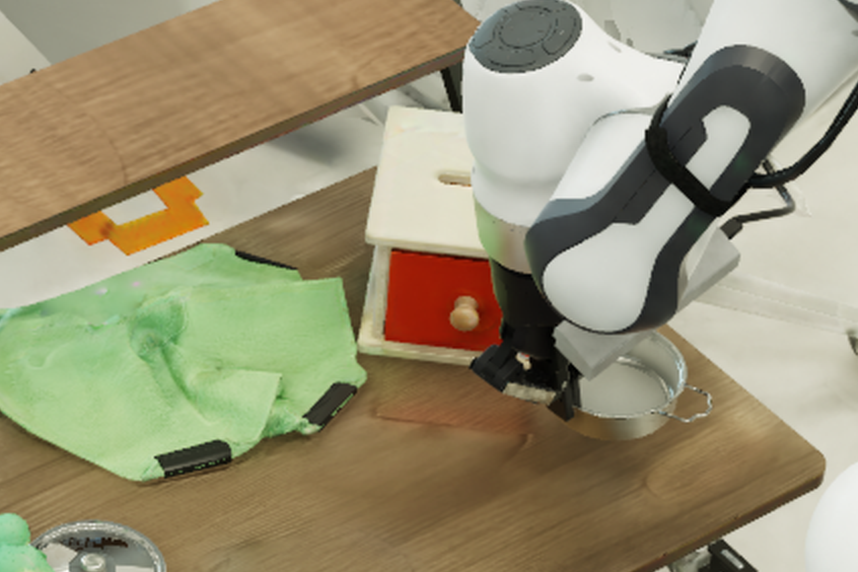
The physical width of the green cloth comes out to 0.26 metres.
